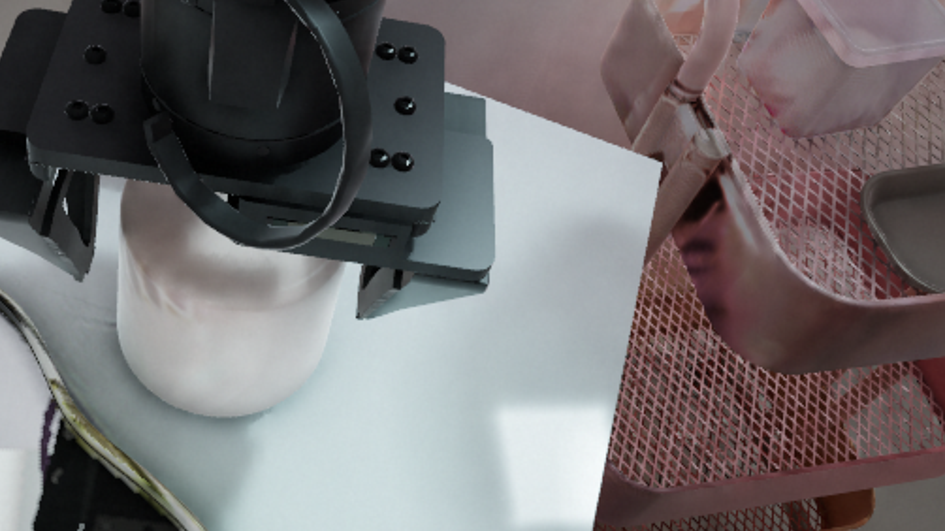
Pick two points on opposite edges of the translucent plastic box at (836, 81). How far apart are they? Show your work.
True span ≈ 11.5 cm
Opposite edges: (747, 41), (893, 108)
Span in pixels = √((893 - 747)² + (108 - 41)²) = 161 px
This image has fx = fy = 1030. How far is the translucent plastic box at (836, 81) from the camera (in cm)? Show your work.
Distance = focal length × true span / span in pixels = 1030 × 11.5 / 161 = 73.6 cm
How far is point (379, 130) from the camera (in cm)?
26.3
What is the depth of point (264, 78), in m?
0.214
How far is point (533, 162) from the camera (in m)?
0.490
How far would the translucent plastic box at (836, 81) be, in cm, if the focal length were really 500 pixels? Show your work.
Distance = focal length × true span / span in pixels = 500 × 11.5 / 161 = 35.7 cm
